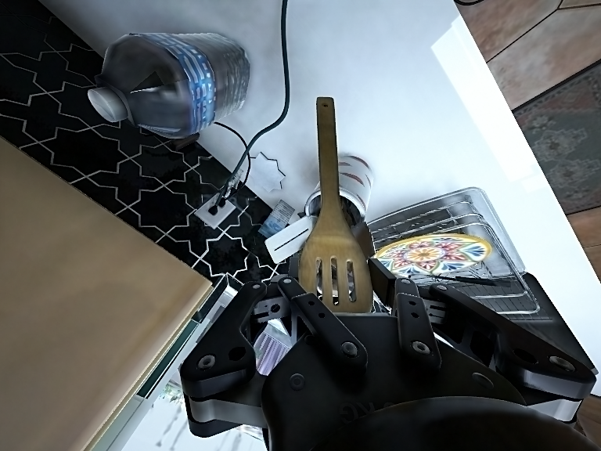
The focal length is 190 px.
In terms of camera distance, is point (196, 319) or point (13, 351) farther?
point (196, 319)

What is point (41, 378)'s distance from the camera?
145 mm

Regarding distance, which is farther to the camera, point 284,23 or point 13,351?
point 284,23

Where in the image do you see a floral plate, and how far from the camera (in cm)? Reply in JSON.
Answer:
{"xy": [433, 250], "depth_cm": 49.1}

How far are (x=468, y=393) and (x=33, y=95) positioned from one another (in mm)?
869

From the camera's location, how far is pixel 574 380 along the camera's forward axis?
0.060 m

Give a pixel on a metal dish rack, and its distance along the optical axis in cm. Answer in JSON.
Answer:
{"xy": [490, 228], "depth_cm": 36.0}

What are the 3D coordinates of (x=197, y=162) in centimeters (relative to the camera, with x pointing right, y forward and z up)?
(-35.1, 63.4, 21.5)

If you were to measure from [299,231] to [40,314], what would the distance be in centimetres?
38.0

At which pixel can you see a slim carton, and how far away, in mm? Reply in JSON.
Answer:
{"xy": [277, 215], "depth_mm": 651}

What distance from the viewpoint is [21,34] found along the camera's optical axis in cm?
47.5

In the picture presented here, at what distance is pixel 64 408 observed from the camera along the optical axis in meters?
0.146

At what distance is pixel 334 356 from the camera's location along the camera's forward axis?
0.207ft

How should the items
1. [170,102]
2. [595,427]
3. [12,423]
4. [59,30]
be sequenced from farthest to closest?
[595,427], [59,30], [170,102], [12,423]

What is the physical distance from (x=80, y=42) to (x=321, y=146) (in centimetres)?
87.7

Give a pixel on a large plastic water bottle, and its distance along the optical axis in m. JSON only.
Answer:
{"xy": [179, 98], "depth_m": 0.320}

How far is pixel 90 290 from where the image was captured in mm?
177

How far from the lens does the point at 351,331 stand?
8.0cm

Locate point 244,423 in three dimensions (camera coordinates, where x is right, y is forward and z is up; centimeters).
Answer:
(-1.8, 6.1, -6.5)

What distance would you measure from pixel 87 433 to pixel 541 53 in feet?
5.621

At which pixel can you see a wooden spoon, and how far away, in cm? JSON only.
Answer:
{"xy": [336, 230], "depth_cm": 17.3}

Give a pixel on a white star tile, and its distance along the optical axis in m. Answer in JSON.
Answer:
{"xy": [264, 177], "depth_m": 0.645}

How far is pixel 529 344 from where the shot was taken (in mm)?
72
